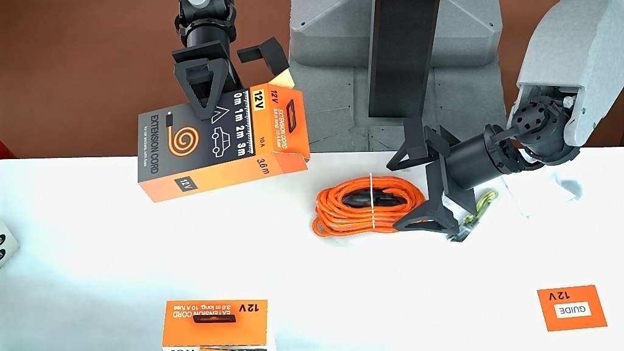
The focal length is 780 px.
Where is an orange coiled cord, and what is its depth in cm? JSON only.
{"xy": [382, 209], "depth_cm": 101.3}
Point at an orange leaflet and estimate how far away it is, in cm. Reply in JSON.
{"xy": [576, 306], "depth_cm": 97.3}
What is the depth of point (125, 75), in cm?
218.7
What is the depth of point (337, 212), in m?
1.016
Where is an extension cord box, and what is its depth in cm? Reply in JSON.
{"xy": [169, 153], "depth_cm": 95.0}
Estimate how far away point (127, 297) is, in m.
0.997
